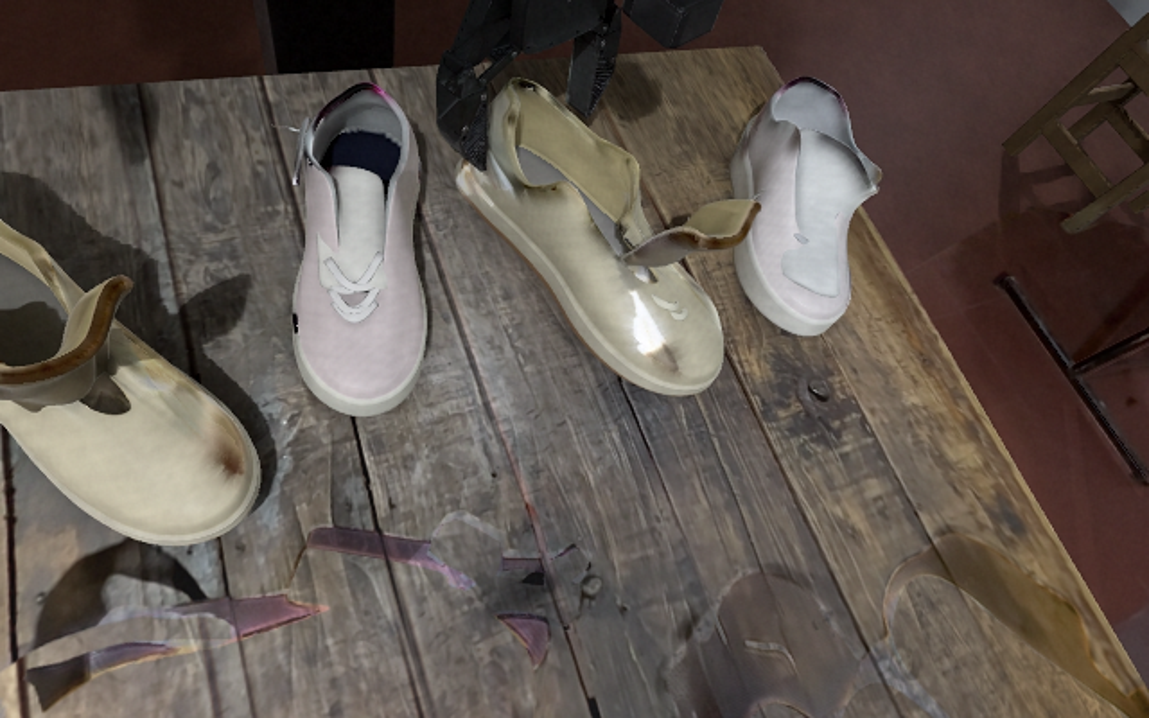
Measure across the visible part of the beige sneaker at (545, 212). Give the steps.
Real size ≈ 23.9 cm
Opposite edges: (456, 165), (710, 300)
Size in pixels = √((710 - 456)² + (300 - 165)²) = 288 px
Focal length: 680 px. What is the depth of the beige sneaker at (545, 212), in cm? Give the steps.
Distance from the camera = focal length × real size / size in pixels = 680 × 23.9 / 288 = 56.4 cm
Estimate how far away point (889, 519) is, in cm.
55.6
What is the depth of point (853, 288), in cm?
66.4
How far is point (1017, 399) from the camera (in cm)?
185.1
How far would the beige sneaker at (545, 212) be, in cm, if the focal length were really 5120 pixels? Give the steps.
Distance from the camera = focal length × real size / size in pixels = 5120 × 23.9 / 288 = 424.9 cm
